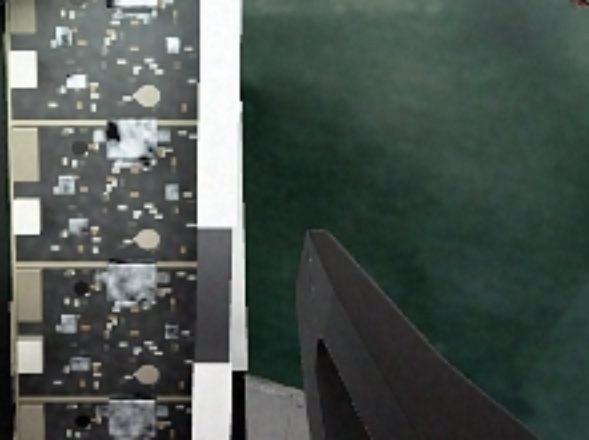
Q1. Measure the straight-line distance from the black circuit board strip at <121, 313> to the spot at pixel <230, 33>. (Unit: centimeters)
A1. It's about 4.7 cm.

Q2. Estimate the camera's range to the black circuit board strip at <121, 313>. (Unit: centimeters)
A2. Roughly 12.7 cm.

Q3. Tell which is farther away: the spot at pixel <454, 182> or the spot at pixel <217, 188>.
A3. It's the spot at pixel <454, 182>.

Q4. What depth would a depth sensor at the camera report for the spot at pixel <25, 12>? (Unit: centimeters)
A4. Roughly 11.2 cm.

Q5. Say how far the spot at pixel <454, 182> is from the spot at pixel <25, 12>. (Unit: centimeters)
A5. ~17.9 cm

